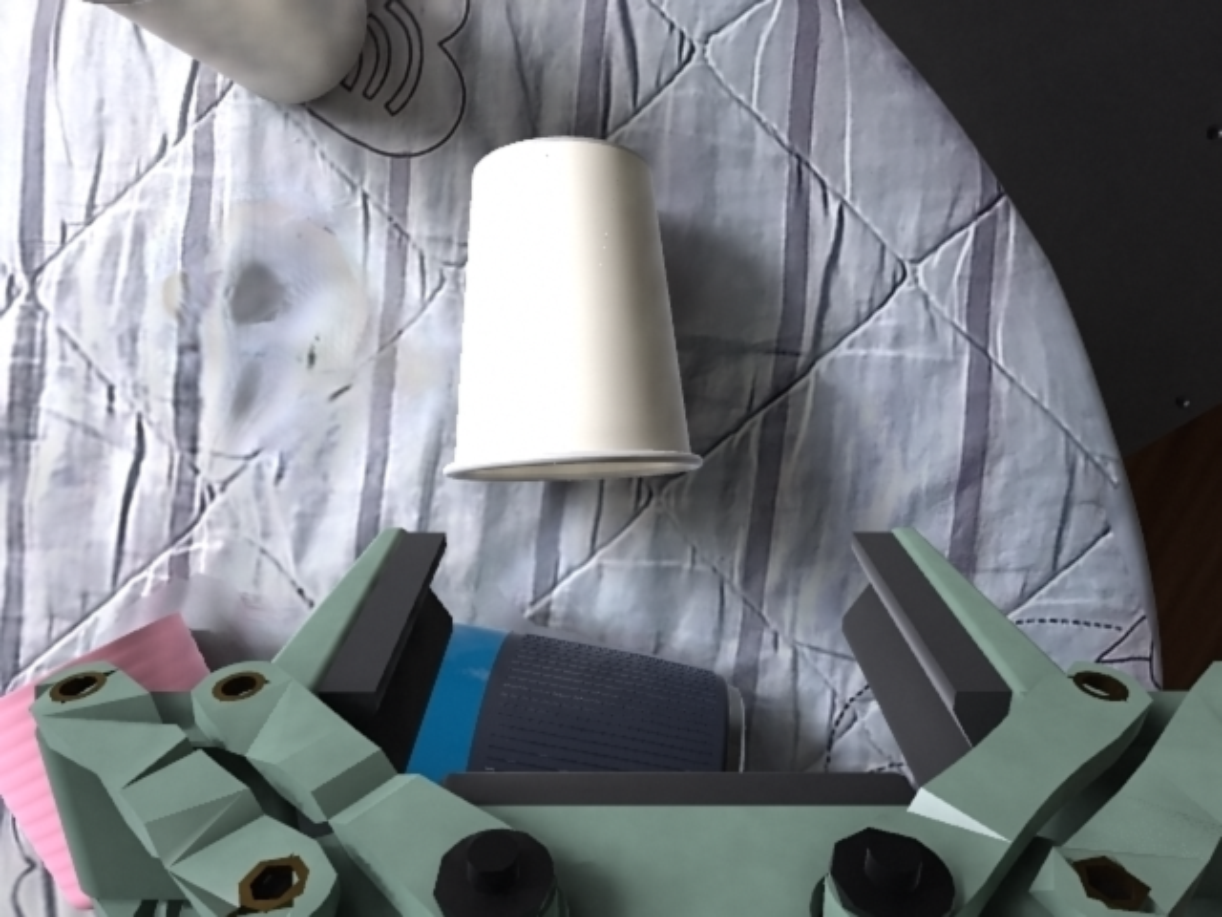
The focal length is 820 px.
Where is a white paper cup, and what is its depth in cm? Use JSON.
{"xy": [550, 316], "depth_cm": 20.3}
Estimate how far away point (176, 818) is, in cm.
8.0
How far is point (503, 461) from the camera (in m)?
0.20
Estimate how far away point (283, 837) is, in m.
0.08
